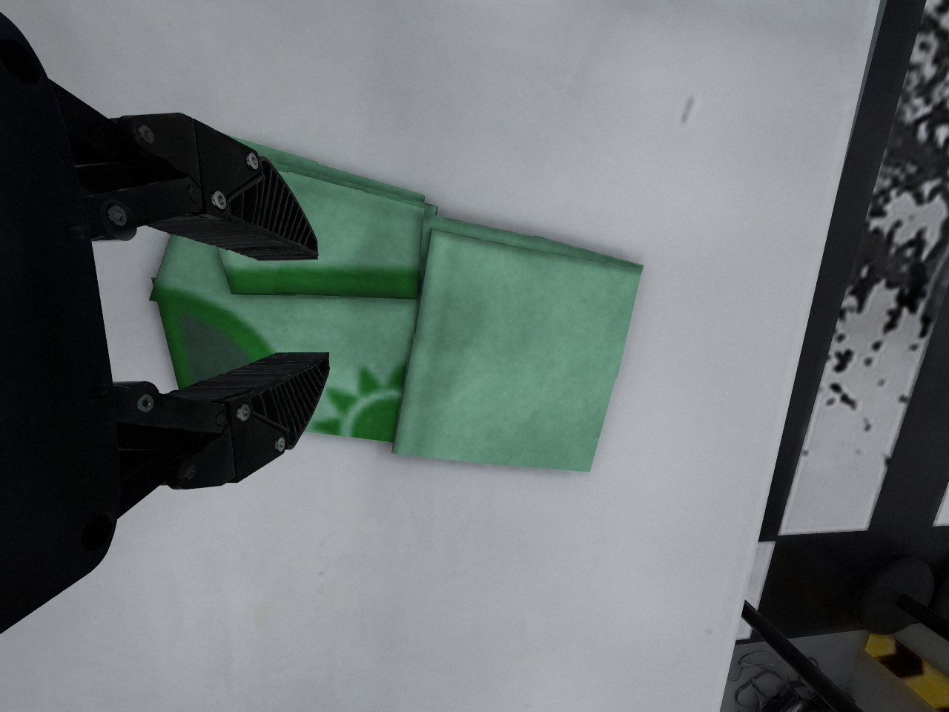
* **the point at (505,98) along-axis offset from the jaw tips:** 95 mm
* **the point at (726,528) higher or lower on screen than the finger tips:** Lower
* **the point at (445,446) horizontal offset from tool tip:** 55 mm right
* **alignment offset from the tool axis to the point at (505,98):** 94 mm right / 129 mm up
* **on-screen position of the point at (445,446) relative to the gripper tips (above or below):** Below
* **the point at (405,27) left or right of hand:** Right
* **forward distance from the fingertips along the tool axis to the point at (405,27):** 77 mm
